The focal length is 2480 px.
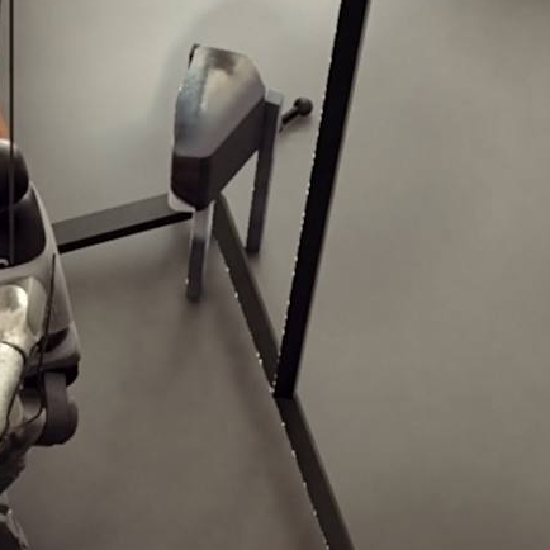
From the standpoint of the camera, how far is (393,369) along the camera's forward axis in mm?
4808

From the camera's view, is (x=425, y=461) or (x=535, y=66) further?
(x=535, y=66)

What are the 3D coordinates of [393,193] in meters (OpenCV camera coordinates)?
(0.239, -0.165, 4.995)

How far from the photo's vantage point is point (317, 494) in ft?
14.927

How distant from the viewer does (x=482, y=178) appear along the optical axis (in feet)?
16.496

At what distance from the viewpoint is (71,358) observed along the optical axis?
155.84 inches

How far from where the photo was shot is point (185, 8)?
16.960ft

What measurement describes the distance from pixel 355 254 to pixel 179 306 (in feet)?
1.216

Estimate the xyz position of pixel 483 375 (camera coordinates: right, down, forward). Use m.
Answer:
(0.405, 0.196, 4.816)

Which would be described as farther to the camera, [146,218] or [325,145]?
[146,218]

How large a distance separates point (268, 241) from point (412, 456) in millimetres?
534

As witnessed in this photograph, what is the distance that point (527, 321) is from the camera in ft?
16.011

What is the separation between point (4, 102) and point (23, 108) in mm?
41

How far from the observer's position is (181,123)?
4363 millimetres

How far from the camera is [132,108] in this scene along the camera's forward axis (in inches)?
198.57

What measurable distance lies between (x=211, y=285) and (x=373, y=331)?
0.330 metres
